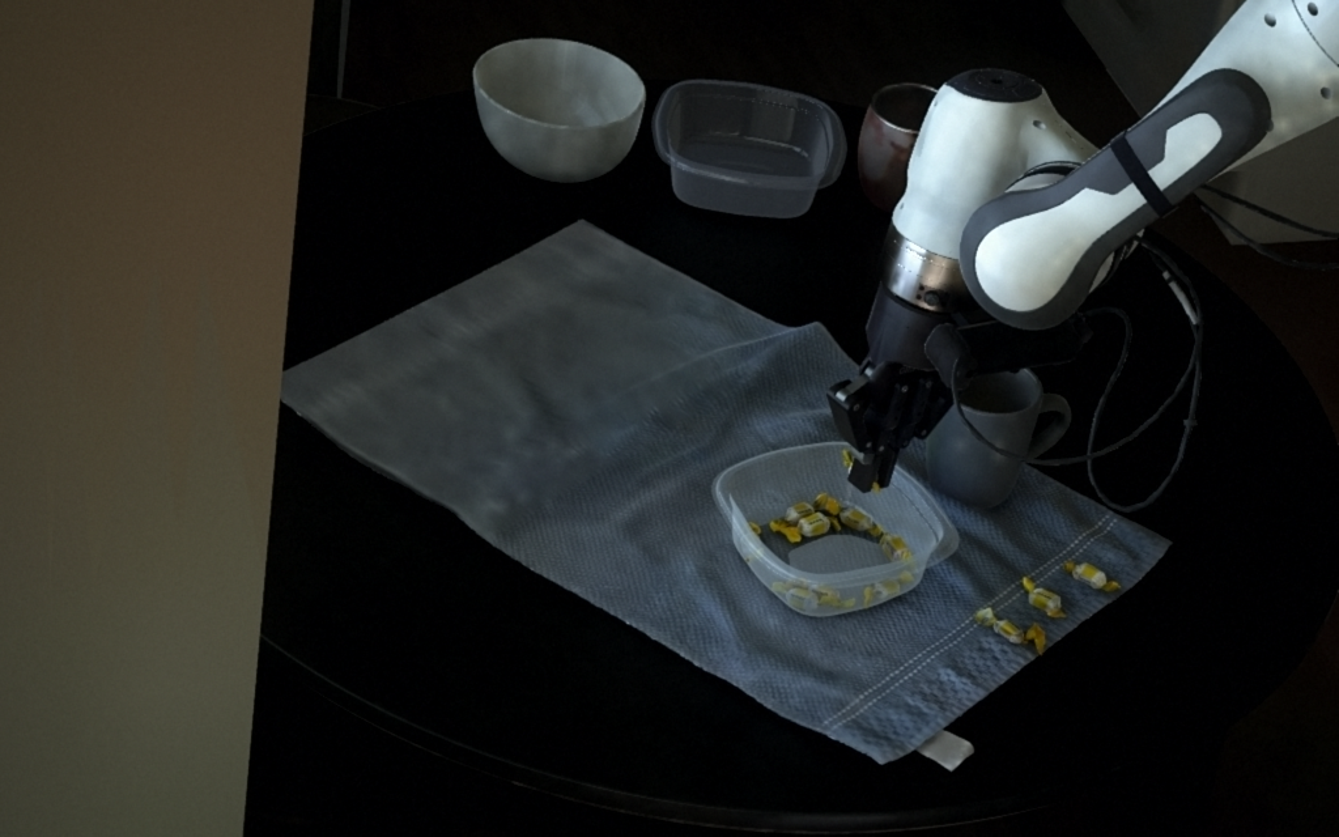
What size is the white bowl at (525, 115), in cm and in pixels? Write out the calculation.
Physical span: about 15.2 cm
Edge pixels: (474, 93), (639, 126)
Span in pixels = sqrt((639 - 474)^2 + (126 - 93)^2) = 168 px
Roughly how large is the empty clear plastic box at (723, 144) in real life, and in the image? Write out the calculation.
Physical span: about 17.6 cm
Edge pixels: (652, 133), (843, 165)
Span in pixels = sqrt((843 - 652)^2 + (165 - 133)^2) = 194 px
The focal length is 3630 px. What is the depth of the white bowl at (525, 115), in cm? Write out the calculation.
Depth = focal length * physical span / span in pixels = 3630 * 15.2 / 168 = 328.4 cm
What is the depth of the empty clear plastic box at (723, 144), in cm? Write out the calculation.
Depth = focal length * physical span / span in pixels = 3630 * 17.6 / 194 = 329.3 cm
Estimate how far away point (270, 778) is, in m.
3.048
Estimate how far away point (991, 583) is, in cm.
290.4
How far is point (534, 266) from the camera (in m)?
3.207
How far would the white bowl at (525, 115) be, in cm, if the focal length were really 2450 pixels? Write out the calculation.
Depth = focal length * physical span / span in pixels = 2450 * 15.2 / 168 = 221.7 cm
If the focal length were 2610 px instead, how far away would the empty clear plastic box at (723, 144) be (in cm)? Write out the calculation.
Depth = focal length * physical span / span in pixels = 2610 * 17.6 / 194 = 236.8 cm
